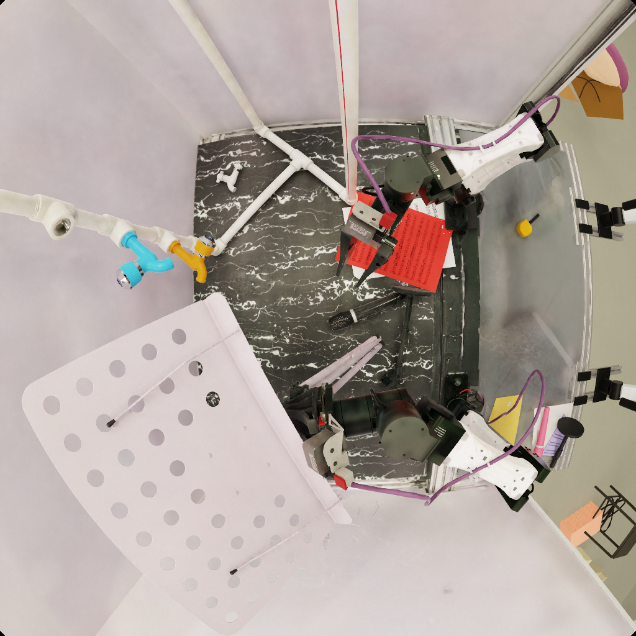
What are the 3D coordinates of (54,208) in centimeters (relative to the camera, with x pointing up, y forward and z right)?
(13.3, 26.2, -32.2)

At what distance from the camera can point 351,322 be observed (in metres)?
0.812

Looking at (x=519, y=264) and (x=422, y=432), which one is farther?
(x=519, y=264)

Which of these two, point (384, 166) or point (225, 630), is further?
point (384, 166)

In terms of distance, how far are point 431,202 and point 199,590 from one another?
2.199ft

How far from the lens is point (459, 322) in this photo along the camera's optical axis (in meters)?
0.823

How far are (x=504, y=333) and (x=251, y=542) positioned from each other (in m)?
0.850

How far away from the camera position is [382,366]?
0.849m

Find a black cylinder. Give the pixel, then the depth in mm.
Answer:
[359,313], 807 mm

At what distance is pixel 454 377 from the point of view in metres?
0.815

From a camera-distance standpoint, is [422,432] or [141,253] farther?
[141,253]

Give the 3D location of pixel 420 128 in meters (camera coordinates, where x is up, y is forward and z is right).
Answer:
(0.589, 0.797, 0.320)

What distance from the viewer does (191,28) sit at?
1.162 feet

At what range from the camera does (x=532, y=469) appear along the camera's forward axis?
0.375m

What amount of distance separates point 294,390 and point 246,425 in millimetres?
131

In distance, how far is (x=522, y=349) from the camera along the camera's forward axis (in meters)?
0.808

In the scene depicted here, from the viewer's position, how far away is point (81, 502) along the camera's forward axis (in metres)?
0.205

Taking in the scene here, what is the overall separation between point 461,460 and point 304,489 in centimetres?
23.7
